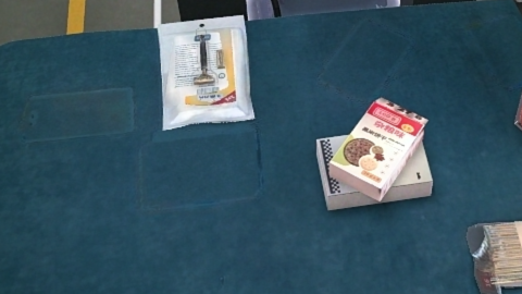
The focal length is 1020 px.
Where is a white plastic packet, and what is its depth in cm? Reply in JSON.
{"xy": [176, 46], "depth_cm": 194.6}
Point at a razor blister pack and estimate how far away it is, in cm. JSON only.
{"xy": [201, 74], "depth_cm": 188.8}
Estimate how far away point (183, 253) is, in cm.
169.8
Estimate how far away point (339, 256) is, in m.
1.70
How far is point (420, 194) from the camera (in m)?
1.76
